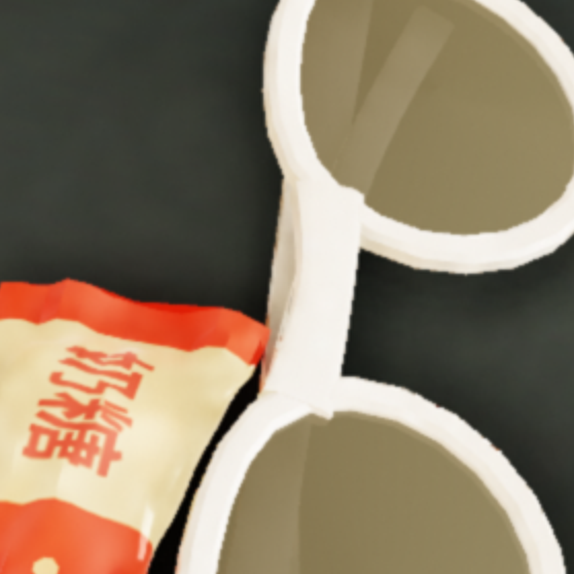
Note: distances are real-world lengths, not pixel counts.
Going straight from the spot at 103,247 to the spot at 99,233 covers 0.2 cm.
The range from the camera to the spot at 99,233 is 37.0 cm.
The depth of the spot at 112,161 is 37.6 cm.
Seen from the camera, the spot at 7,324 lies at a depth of 35.2 cm.
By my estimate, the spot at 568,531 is 34.5 cm from the camera.
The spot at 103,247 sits 36.8 cm from the camera.
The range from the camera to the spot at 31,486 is 33.1 cm.
